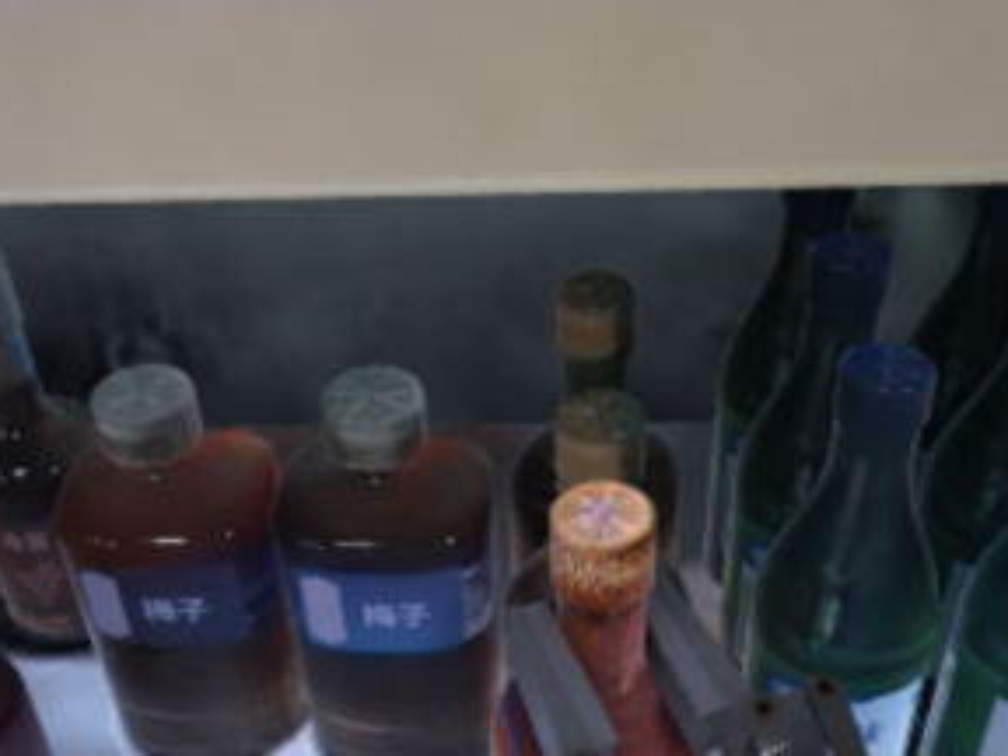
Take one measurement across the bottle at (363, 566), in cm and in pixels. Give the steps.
Physical span ≈ 8.2 cm
Edges: (280, 571), (496, 559)
Span in pixels = √((496 − 280)² + (571 − 559)²) = 216 px
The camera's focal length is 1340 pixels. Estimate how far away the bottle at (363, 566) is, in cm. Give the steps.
Depth = focal length × physical span / span in pixels = 1340 × 8.2 / 216 = 50.9 cm
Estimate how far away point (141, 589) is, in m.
0.509
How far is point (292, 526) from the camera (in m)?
0.496
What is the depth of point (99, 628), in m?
0.530
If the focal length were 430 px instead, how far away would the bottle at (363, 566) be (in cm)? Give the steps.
Depth = focal length × physical span / span in pixels = 430 × 8.2 / 216 = 16.3 cm
